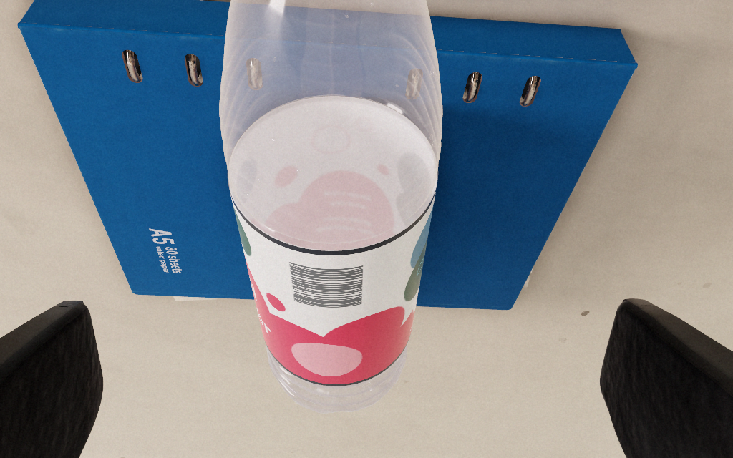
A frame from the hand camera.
The water bottle at (x=316, y=111) sits 135 mm from the camera.
Measured from the camera, the closer of the surface at (x=625, y=151) and the surface at (x=507, y=315) is the surface at (x=625, y=151).
The surface at (x=627, y=64) appears at a camera distance of 195 mm.
From the camera's viewpoint, the farther of the surface at (x=200, y=440) and the surface at (x=522, y=13) is the surface at (x=200, y=440).
In this image, the depth of the surface at (x=119, y=320) is roughly 346 mm.
The camera sees the surface at (x=222, y=159) at a depth of 229 mm.
